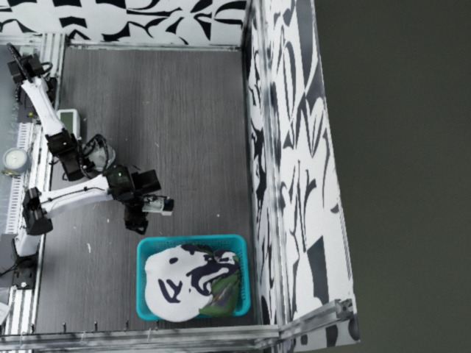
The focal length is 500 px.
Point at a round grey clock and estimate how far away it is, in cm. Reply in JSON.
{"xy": [12, 161], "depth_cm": 176.6}
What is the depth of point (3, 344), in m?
1.171
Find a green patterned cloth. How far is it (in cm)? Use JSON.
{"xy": [221, 299], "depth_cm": 157.5}
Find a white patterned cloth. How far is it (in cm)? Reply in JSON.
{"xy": [174, 280], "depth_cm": 157.9}
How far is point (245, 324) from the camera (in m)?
1.671
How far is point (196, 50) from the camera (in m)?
2.072
